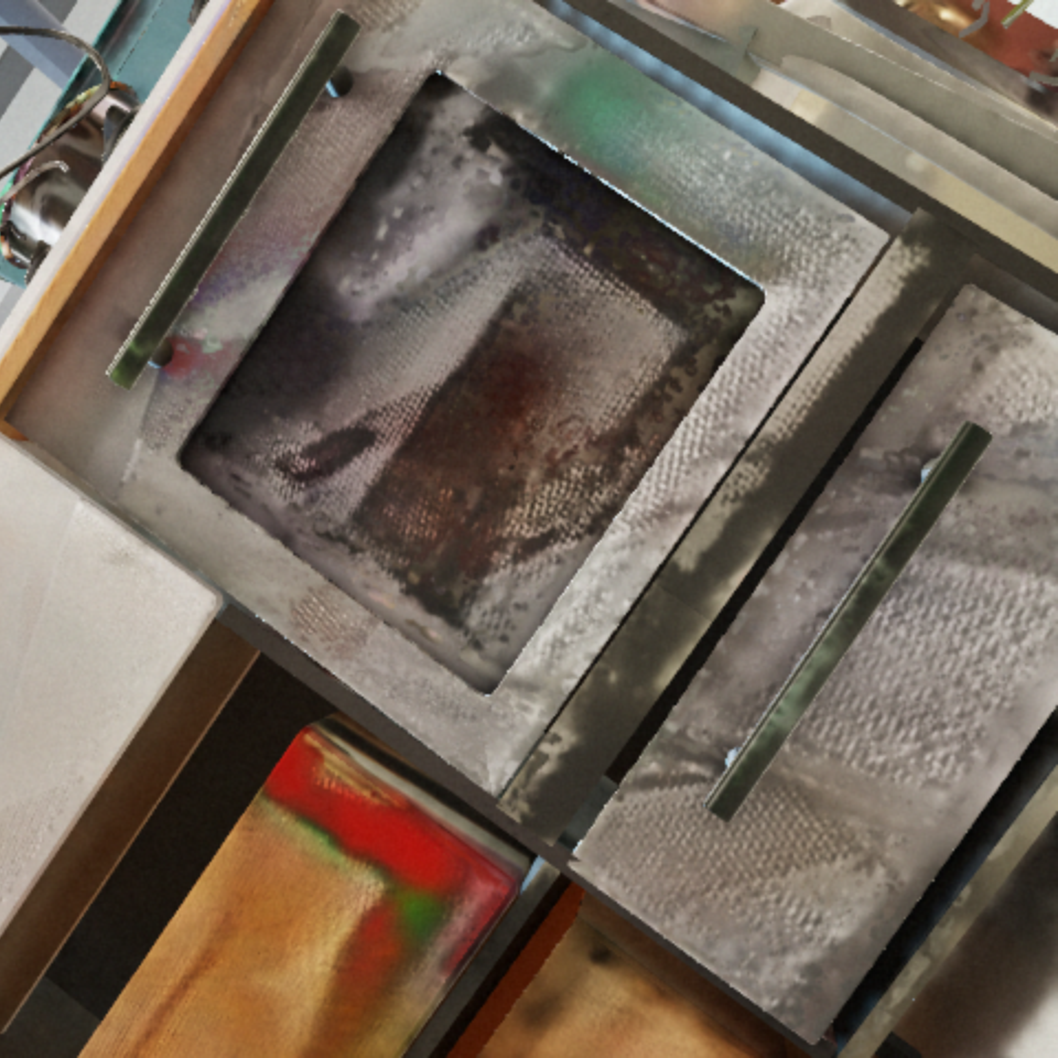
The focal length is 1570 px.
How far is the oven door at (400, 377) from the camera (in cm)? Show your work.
Real size: about 31.5 cm
Edge pixels: (242, 603), (623, 61)
Size in pixels = sqrt((623 - 242)^2 + (603 - 61)^2) = 663 px
Depth = focal length * real size / size in pixels = 1570 * 31.5 / 663 = 74.6 cm
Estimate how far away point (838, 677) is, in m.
0.713
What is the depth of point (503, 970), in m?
1.001
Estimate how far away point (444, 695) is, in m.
0.749
